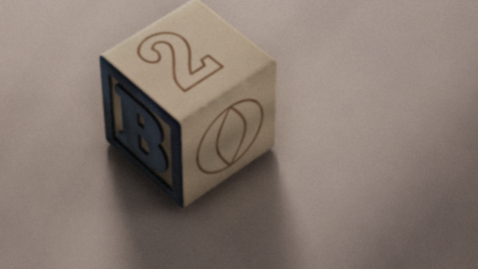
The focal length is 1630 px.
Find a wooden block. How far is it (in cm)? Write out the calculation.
Pixel: (162, 78)
Edge pixels: (142, 29), (238, 170)
Apparent size = √((238 - 142)² + (170 - 29)²) = 171 px
True size ≈ 4.1 cm
Depth = focal length × true size / apparent size = 1630 × 4.1 / 171 = 39.1 cm
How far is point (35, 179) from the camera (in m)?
0.398
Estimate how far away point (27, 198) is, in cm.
39.3
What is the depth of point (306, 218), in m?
0.390
